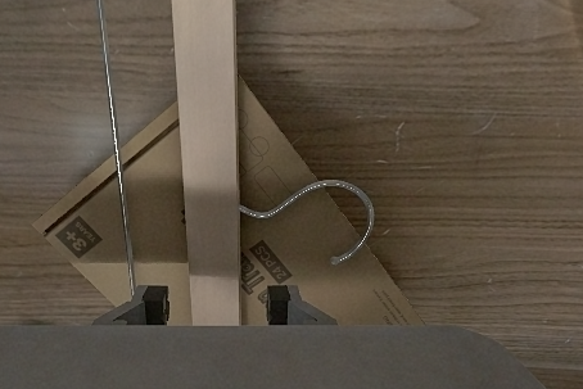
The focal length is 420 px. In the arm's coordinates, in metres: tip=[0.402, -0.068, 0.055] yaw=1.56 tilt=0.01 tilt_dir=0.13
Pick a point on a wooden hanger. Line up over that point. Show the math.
Wooden hanger: pixel (208, 102)
Spot straight below the gripper: (219, 271)
Error right in the image ~ -0.004 m
Error up in the image ~ 0.091 m
Image right, in the arm's axes = (cos(yaw), sin(yaw)) = (cos(1.56), sin(1.56)) = (0.011, 1.000)
Image up, in the arm's axes = (-sin(yaw), cos(yaw)) = (-1.000, 0.011)
Move = error right * image right + error up * image up = -0.004 * (0.011, 1.000) + 0.091 * (-1.000, 0.011) = (-0.091, -0.003) m
Target = tip + move = (0.402, -0.068) + (-0.091, -0.003) = (0.311, -0.071) m
Distance to move = sqrt((-0.091)**2 + (-0.003)**2) = 0.091 m
Lined up before moving (within 0.02 m)? 0.091 >= 0.02, so no
